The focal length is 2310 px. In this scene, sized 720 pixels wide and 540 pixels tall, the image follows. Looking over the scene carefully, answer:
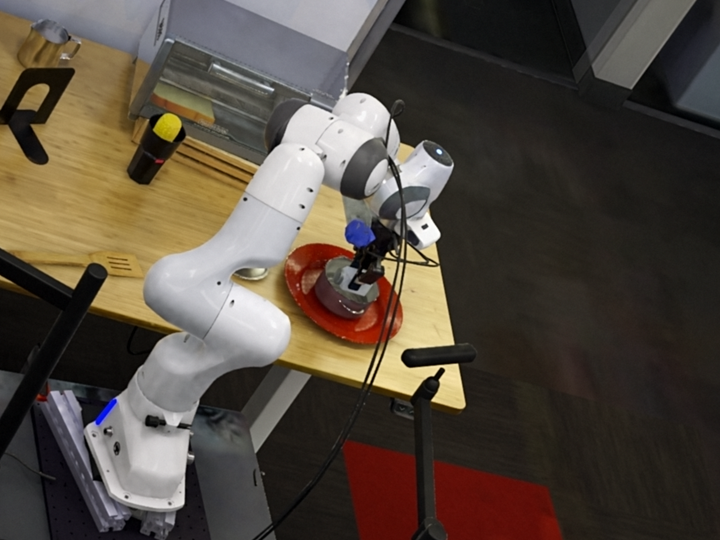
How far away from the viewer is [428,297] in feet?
15.125

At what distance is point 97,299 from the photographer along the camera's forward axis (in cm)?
413.3

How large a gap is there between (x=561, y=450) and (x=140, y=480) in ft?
7.288

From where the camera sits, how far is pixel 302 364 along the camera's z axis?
4.283 m

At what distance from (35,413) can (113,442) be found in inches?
7.18

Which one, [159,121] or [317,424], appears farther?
[317,424]

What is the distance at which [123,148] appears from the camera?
4466 mm

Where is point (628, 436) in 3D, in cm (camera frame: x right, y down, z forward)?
(70.5, 43.6, 605.6)

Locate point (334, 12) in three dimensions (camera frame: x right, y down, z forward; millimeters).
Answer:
(-53, -530, 4749)

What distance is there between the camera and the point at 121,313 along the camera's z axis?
4.138 metres

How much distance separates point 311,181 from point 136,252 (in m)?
0.655

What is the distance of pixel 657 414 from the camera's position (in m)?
6.188

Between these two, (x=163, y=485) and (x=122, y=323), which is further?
(x=122, y=323)

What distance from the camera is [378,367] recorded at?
3.761 metres

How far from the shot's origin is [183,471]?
12.703 feet

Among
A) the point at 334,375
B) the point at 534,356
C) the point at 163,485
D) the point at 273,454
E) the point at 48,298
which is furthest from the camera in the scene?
the point at 534,356

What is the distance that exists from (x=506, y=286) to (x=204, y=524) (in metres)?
2.409
